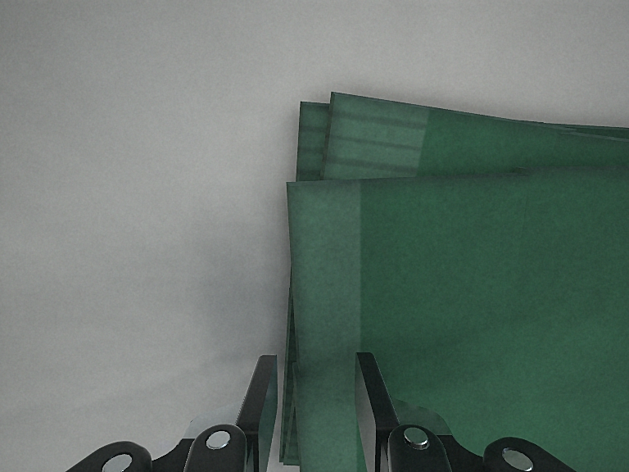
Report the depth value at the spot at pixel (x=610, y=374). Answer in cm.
Roughly 12.6 cm.
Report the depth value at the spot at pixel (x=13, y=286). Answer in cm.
Roughly 11.9 cm.
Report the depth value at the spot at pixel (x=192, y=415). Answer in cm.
Roughly 13.7 cm.
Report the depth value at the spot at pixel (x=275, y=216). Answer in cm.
Roughly 11.8 cm.
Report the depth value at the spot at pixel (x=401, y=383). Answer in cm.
Roughly 12.3 cm.
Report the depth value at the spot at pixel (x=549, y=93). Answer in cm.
Roughly 11.2 cm.
